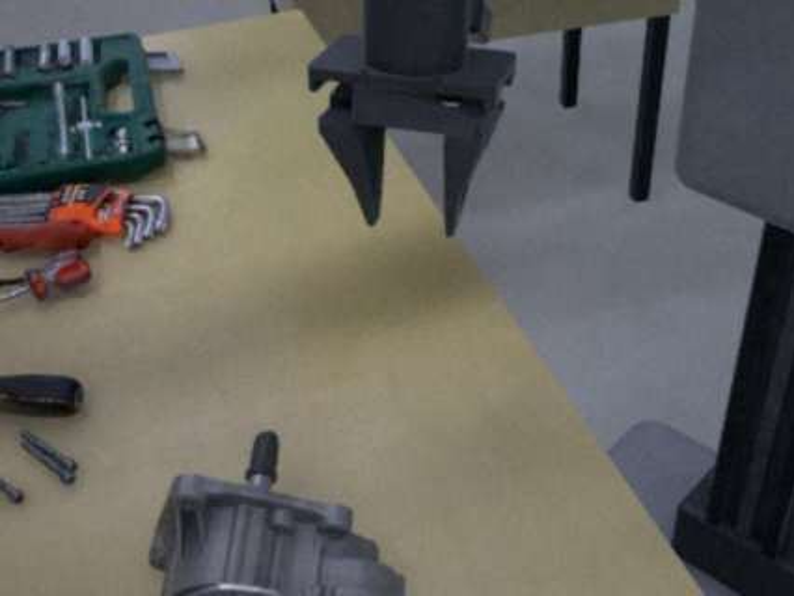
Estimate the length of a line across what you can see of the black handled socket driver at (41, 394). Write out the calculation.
Real span ≈ 2.7 cm
Edge pixels: (41, 374), (41, 416)
Apparent span = 416 - 374 = 42 px
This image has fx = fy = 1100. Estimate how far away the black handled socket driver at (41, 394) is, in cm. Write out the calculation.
Distance = focal length · real span / apparent span = 1100 · 2.7 / 42 = 70.7 cm
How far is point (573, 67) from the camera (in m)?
2.406
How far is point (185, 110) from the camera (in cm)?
103.0
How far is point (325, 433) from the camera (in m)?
0.710
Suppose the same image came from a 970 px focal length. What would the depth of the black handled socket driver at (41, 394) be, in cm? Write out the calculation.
Distance = focal length · real span / apparent span = 970 · 2.7 / 42 = 62.4 cm
